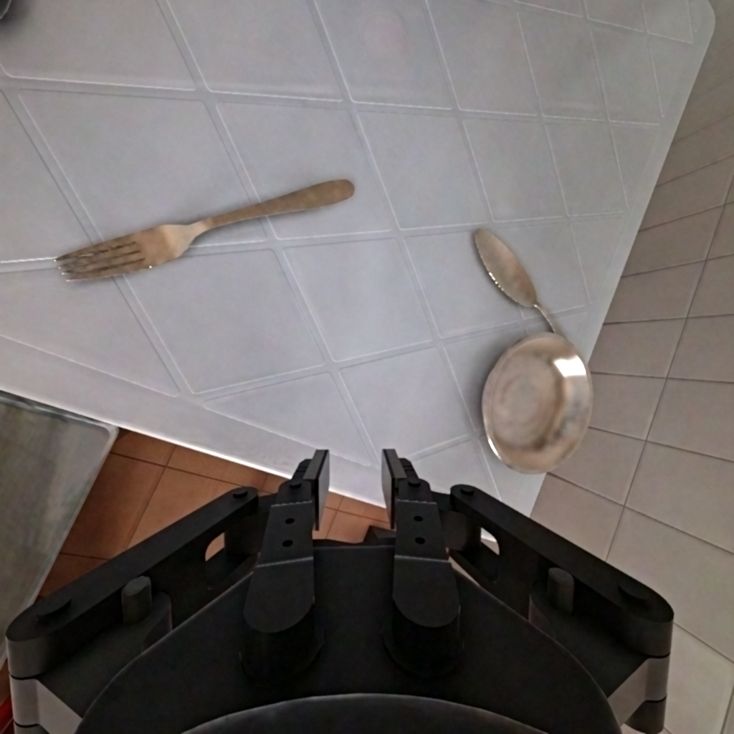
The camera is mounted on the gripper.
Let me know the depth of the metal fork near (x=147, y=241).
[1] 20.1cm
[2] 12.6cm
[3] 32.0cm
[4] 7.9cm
1
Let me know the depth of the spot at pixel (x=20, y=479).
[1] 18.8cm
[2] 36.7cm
1
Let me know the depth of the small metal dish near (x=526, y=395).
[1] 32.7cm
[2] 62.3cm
1
